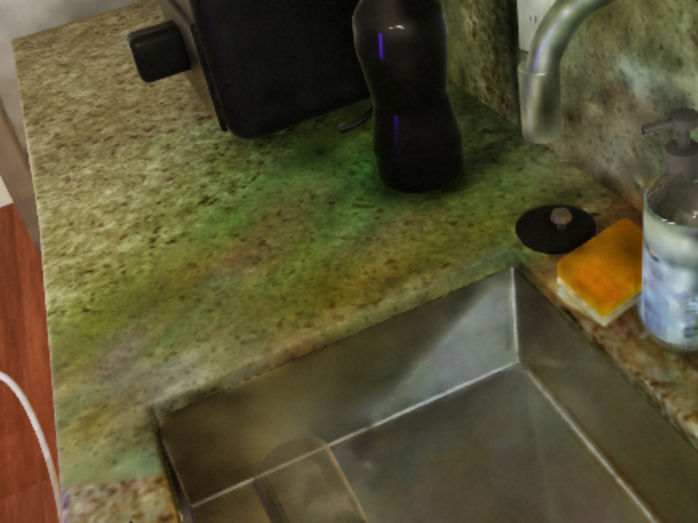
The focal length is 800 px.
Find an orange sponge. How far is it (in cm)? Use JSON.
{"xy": [602, 293], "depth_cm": 72.0}
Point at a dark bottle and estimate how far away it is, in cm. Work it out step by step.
Position in the image: (396, 15)
Endpoints: (370, 90), (448, 79)
Span in pixels = sqrt((448 - 370)**2 + (90 - 79)**2) = 79 px
True span ~ 8.9 cm
Distance from the camera = focal length * true span / span in pixels = 800 * 8.9 / 79 = 90.1 cm
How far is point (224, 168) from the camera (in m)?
1.077
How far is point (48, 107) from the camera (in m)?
1.347
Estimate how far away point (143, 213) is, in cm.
101.4
